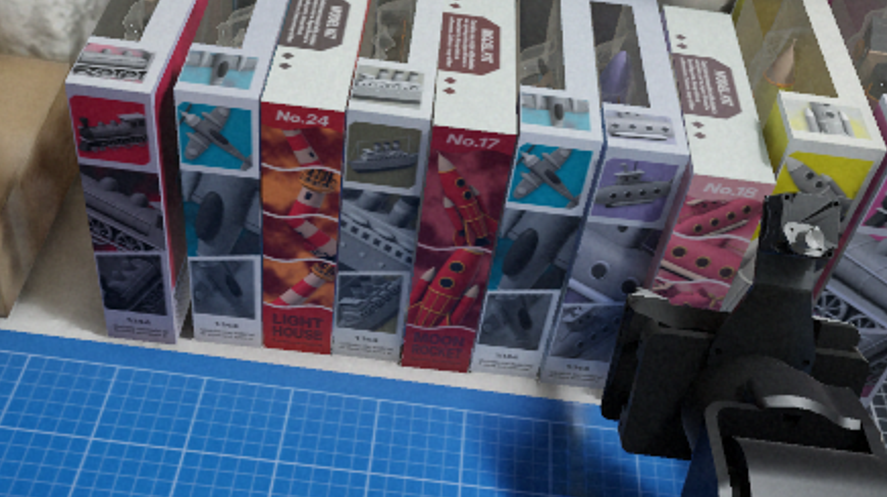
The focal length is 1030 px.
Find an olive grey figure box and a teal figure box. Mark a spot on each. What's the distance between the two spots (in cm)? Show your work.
Olive grey figure box: at (386, 172), depth ≈ 51.1 cm
Teal figure box: at (217, 141), depth ≈ 50.1 cm
Offset across the image ≈ 8.3 cm
Depth offset = 51.1 − 50.1 = 1.0 cm
Distance = √(offset across the image² + depth offset²) = √(8.3² + 1.0²) = 8.4 cm
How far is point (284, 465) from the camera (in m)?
0.551
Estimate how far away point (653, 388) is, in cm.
46.7
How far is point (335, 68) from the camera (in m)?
0.510
